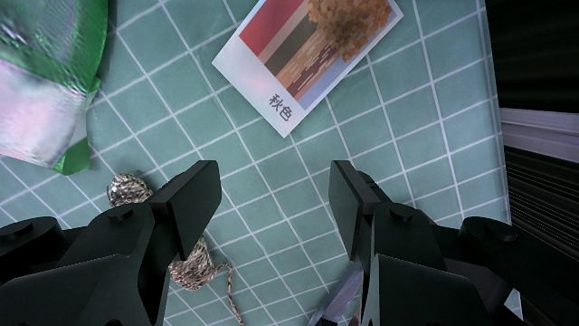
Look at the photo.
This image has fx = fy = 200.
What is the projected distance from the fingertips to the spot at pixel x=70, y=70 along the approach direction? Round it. Roughly 0.11 m.
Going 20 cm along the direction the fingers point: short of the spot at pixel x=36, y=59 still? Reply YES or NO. NO.
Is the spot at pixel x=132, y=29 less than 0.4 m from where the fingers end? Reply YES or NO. YES.
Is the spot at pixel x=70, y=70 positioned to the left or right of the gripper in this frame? The answer is left.
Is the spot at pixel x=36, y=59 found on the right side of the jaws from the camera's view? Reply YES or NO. NO.
